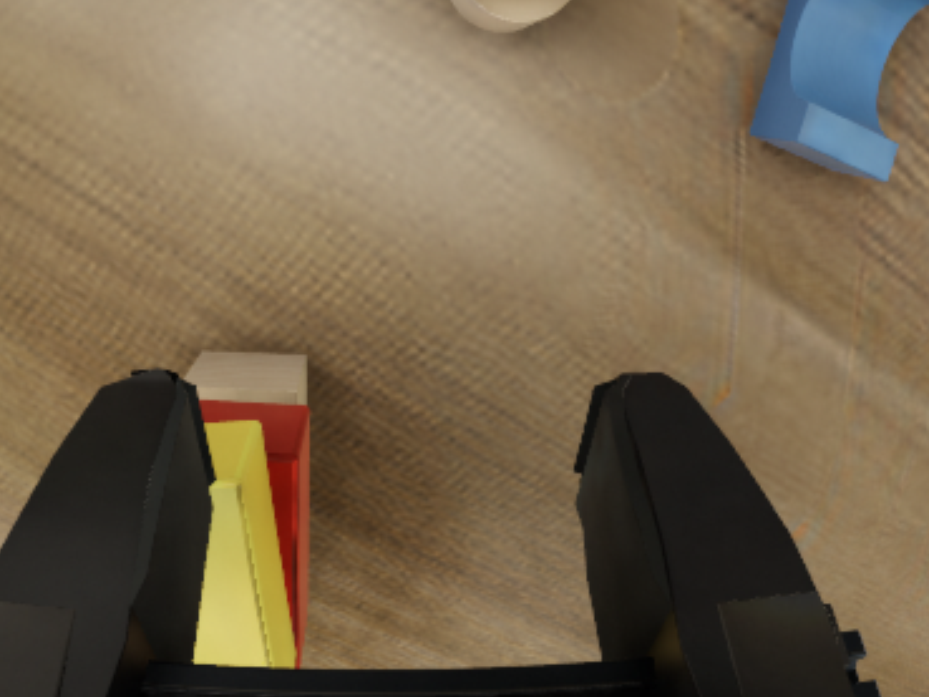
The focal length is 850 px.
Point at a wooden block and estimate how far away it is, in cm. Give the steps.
Position in the image: (247, 368)
Edges: (186, 373), (306, 380)
Span in the image = sqrt((306 - 186)^2 + (380 - 373)^2) = 120 px
True span: about 3.1 cm
Depth = focal length * true span / span in the image = 850 * 3.1 / 120 = 22.0 cm
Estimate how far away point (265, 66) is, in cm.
21.2
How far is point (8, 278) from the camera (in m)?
0.23
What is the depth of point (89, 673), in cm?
6.8
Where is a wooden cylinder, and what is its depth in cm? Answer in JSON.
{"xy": [504, 3], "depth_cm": 17.9}
